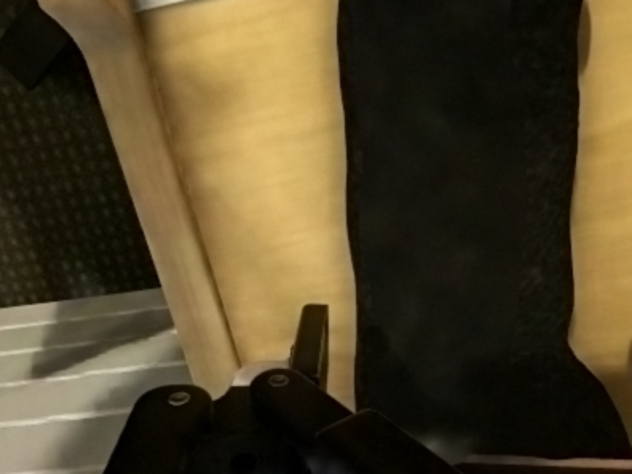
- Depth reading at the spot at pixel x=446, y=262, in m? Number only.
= 0.17
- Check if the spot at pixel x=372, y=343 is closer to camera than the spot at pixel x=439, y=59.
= no
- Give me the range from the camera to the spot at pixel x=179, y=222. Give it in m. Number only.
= 0.20
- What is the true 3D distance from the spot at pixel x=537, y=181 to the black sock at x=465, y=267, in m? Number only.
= 0.03
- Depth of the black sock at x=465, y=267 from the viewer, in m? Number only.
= 0.17
